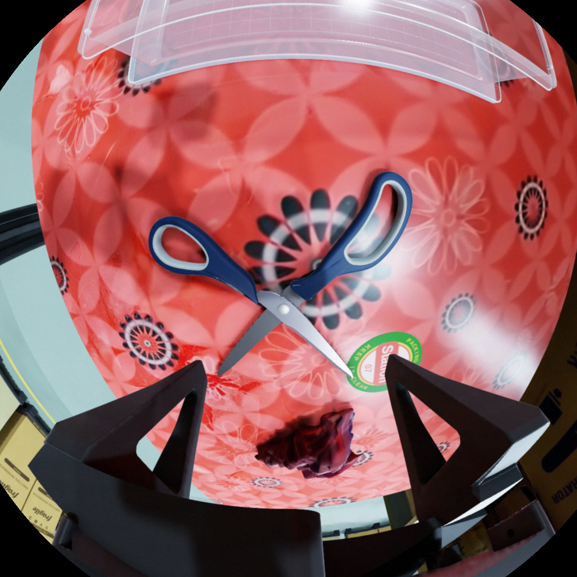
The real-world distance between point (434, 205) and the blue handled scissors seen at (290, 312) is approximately 13.2 centimeters.
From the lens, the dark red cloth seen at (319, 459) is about 19.6 centimeters away.
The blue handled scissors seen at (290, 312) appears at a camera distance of 17.4 centimeters.
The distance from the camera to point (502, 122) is 11.5 centimeters.
